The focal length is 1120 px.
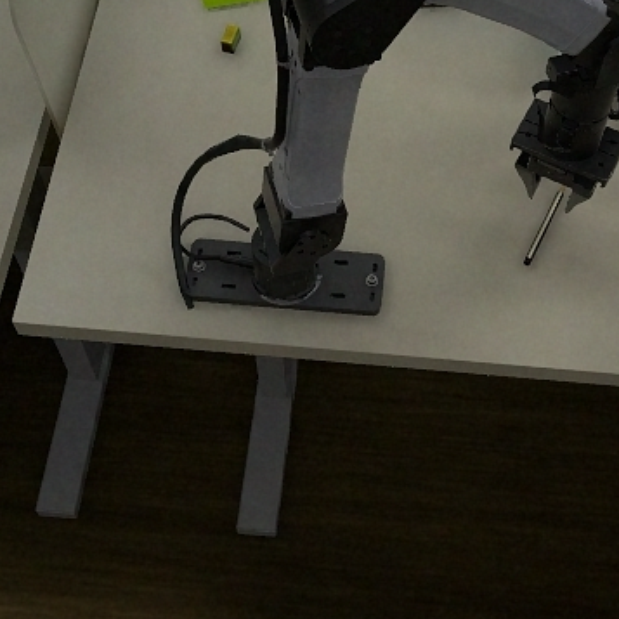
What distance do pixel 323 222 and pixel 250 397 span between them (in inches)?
45.47

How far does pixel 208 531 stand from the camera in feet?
6.615

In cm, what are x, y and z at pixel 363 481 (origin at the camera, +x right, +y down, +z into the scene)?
(9.9, 31.6, 205.7)

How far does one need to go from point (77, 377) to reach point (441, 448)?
691 millimetres

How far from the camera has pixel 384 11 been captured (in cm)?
80.5

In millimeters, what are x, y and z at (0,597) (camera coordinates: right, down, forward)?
(-528, 495, 1967)

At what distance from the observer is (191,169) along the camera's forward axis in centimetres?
108.8

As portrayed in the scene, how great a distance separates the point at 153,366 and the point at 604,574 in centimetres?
92.9

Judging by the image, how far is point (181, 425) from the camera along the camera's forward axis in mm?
2123

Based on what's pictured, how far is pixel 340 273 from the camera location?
45.36 inches

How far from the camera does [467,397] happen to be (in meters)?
2.137

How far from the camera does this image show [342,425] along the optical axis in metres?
2.115

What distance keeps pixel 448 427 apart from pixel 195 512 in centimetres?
49.4

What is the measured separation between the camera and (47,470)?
2.052 meters

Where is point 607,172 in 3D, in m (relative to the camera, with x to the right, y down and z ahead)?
(0.283, -0.131, 1.055)

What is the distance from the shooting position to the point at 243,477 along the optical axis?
206.7 cm
